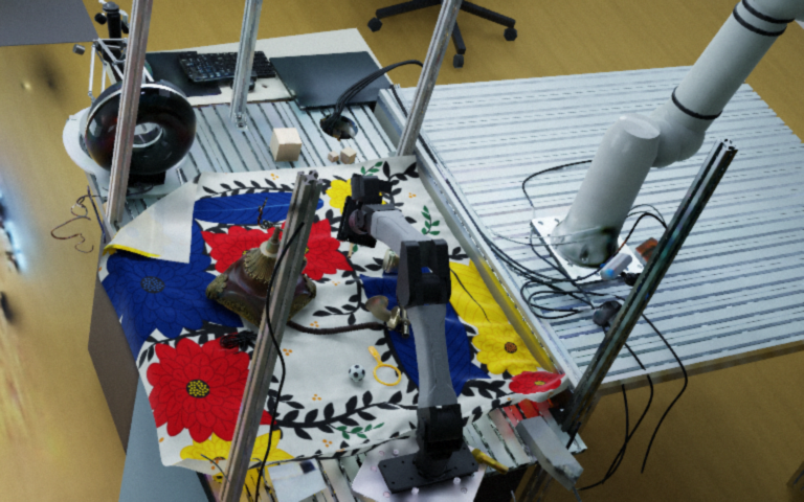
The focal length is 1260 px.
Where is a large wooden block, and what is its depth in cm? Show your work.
Pixel: (288, 145)
Edges: (284, 128), (286, 160)
Span in the image = sqrt((286 - 284)^2 + (160 - 128)^2) = 32 px
Actual span ≈ 7.9 cm
Depth = focal length * actual span / span in the image = 1260 * 7.9 / 32 = 311.1 cm
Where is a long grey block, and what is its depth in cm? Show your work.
Pixel: (546, 439)
Edges: (523, 419), (575, 484)
Span in the image = sqrt((575 - 523)^2 + (484 - 419)^2) = 83 px
Actual span ≈ 17.1 cm
Depth = focal length * actual span / span in the image = 1260 * 17.1 / 83 = 259.6 cm
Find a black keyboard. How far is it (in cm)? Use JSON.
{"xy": [198, 74], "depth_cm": 321.7}
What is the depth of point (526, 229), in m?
3.02
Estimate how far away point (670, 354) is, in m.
2.82
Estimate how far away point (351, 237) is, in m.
2.78
